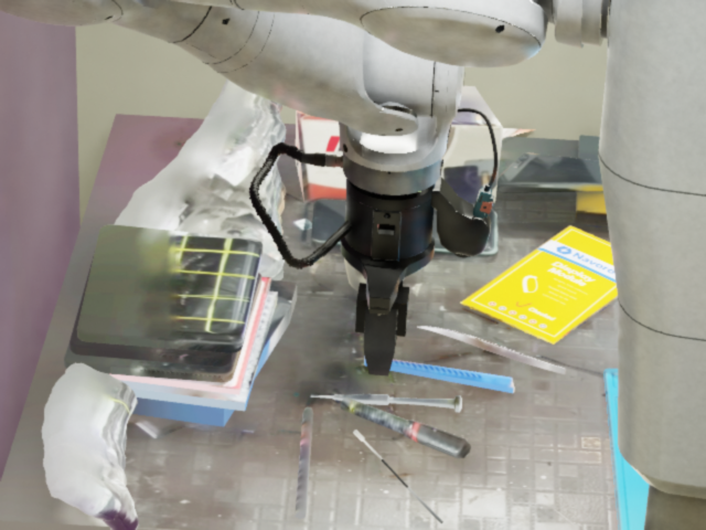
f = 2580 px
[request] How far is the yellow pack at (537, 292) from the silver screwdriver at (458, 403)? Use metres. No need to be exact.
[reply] 0.2 metres
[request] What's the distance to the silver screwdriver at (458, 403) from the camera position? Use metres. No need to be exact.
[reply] 2.1 metres
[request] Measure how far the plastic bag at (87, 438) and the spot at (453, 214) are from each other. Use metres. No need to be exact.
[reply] 0.3 metres
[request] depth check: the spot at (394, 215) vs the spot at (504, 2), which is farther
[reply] the spot at (394, 215)
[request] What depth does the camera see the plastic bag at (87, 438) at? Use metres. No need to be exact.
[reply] 2.0 metres
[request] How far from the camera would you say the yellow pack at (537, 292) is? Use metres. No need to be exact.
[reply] 2.2 metres
